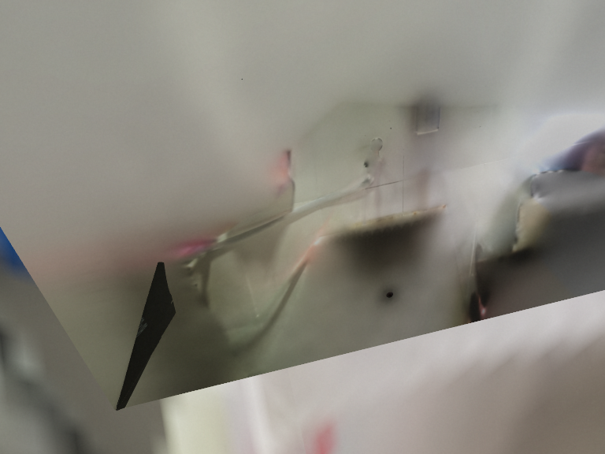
(1) depth from camera for the spot at pixel column 133, row 335
Solution: ~6.1 ft.
(2) The spot at pixel column 108, row 166 is it farther from camera than the spot at pixel column 504, row 298? Return a boolean.
Solution: False
(3) Based on this photo, what's the distance between the spot at pixel column 30, row 231 and the spot at pixel column 133, row 335?
Solution: ~2.0 ft.
(4) Let me know the depth of the spot at pixel column 313, row 202.
Solution: ~5.5 ft.
(5) If I drew a straight line from the spot at pixel column 603, row 133 to the spot at pixel column 232, row 228, how long would it be?
Solution: ~5.0 ft.
(6) What's the camera depth reading for the spot at pixel column 30, row 231?
Solution: ~5.0 ft.
